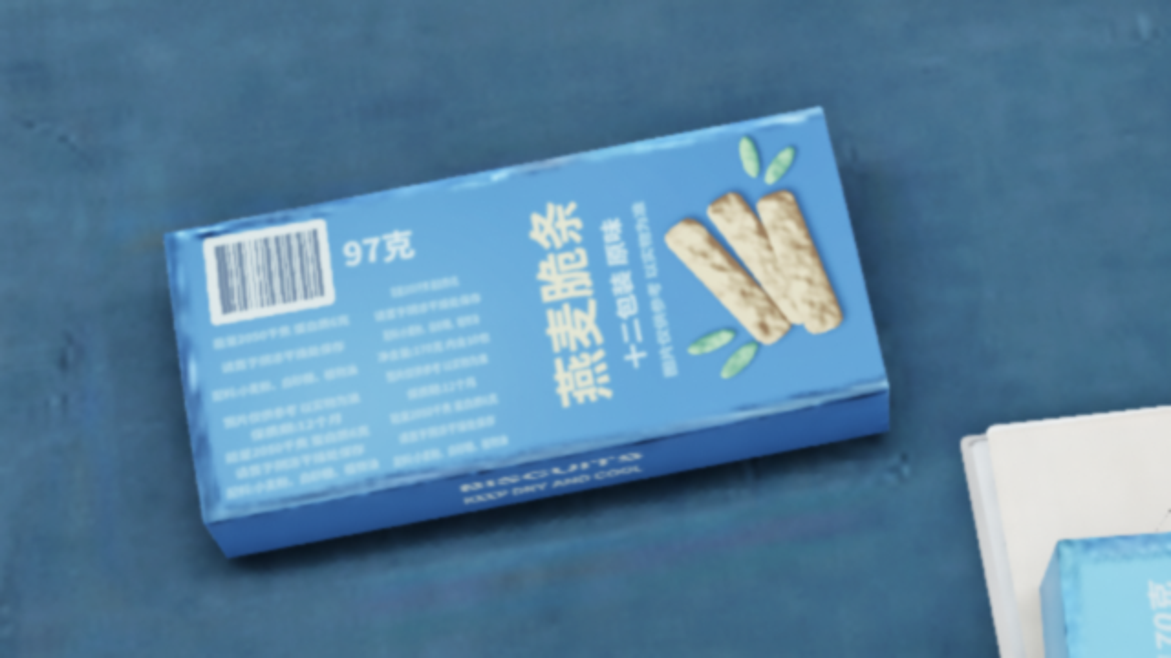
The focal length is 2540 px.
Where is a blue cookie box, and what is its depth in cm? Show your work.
Pixel: (465, 404)
Edge pixels: (185, 398), (861, 267)
Size in pixels = sqrt((861 - 185)^2 + (398 - 267)^2) = 689 px
Real size ≈ 21.2 cm
Distance = focal length * real size / size in pixels = 2540 * 21.2 / 689 = 78.2 cm
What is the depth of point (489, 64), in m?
0.860
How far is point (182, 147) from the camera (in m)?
0.855
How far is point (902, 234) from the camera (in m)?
0.830
